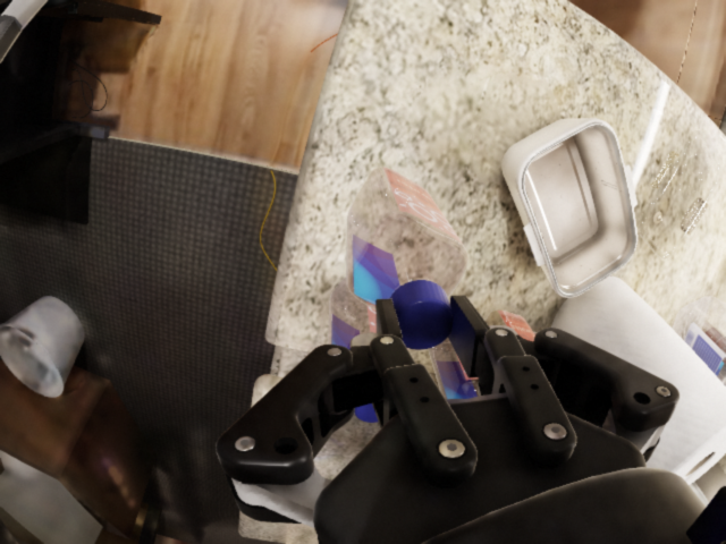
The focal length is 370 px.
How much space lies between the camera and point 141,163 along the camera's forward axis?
3.801 feet

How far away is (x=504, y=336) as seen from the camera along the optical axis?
0.123 meters

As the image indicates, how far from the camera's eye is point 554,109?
1.070 ft

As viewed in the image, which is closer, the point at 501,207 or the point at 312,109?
the point at 501,207

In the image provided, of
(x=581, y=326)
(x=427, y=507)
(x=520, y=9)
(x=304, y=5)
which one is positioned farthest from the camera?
(x=304, y=5)

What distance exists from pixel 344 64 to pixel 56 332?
5.847 ft

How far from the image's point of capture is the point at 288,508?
0.073 meters

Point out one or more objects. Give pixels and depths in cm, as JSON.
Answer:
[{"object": "white tapered container", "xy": [43, 336], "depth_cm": 119.4}, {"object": "white rectangular container", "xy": [573, 176], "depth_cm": 35.7}]

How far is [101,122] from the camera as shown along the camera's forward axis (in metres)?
1.061

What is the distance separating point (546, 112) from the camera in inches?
12.92

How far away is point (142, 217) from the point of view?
1261 mm

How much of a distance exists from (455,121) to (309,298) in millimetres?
252

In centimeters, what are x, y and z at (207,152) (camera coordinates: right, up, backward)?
(-55.0, 42.2, -116.9)

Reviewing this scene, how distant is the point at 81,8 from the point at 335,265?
0.883m

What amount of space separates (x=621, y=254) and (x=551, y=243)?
8.9cm

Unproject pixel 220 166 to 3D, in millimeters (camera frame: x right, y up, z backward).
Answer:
(-503, 375, -1197)

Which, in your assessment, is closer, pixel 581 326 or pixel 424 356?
pixel 581 326

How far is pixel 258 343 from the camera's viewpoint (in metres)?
1.592
